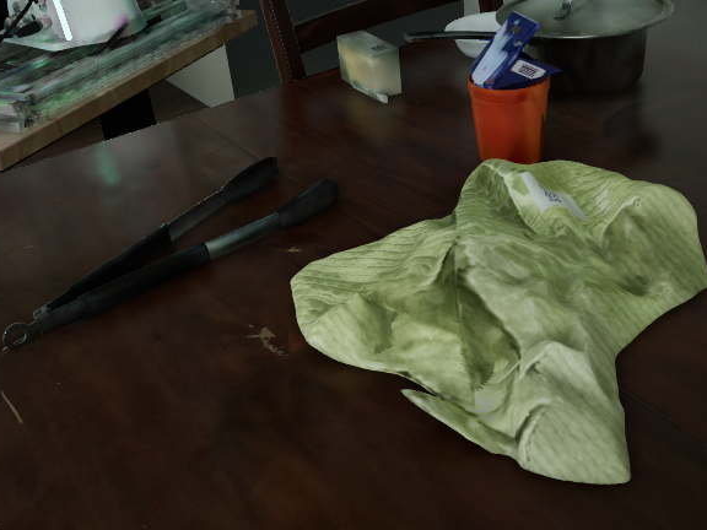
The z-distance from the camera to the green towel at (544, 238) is 23.5 inches.
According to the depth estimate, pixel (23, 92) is 39.2 inches from the camera.
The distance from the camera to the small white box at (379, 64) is 37.8 inches.
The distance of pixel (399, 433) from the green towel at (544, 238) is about 7.7 inches.
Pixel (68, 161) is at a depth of 36.2 inches.
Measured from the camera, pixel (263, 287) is 25.6 inches away.
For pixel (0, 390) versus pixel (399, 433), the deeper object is pixel (0, 390).
